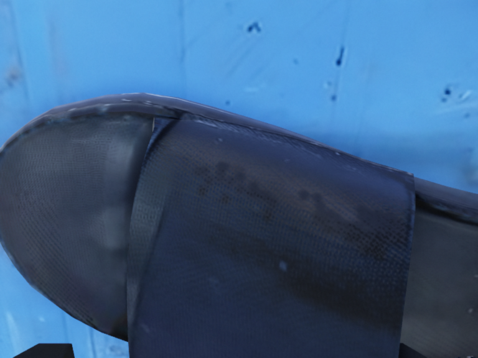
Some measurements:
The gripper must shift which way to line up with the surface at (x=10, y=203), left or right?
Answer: left
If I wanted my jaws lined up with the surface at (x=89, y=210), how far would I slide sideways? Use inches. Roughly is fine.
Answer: 2 inches to the left
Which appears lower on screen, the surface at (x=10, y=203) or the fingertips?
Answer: the fingertips
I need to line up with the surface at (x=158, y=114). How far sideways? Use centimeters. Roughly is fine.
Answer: 2 centimeters to the left
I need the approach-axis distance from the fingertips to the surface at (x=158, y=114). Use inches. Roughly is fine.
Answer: approximately 1 inch
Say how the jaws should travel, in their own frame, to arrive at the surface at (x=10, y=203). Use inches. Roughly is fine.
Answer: 3 inches to the left, 1 inch up and 1 inch forward
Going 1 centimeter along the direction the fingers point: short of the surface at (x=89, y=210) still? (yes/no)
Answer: yes
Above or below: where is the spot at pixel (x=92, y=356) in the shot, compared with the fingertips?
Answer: below
